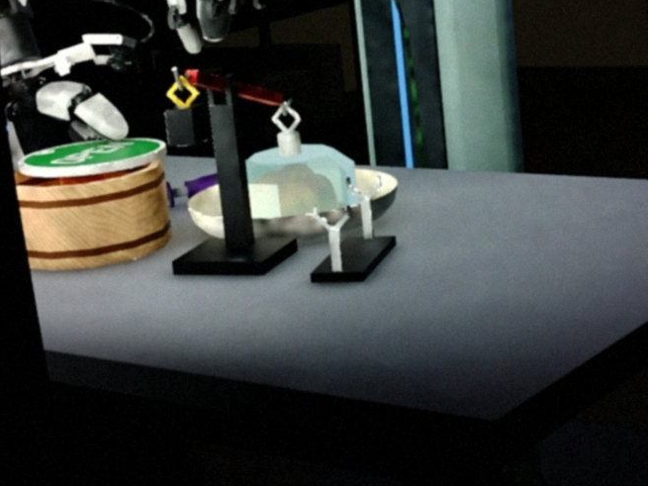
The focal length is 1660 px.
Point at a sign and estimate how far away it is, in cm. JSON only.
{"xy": [136, 154], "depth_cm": 151.5}
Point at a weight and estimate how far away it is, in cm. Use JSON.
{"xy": [187, 128], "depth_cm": 132.8}
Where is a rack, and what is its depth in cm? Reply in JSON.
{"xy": [359, 253], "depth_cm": 137.9}
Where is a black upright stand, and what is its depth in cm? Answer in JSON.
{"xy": [248, 261], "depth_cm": 137.8}
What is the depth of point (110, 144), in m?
1.590
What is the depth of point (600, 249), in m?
1.342
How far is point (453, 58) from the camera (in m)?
1.929
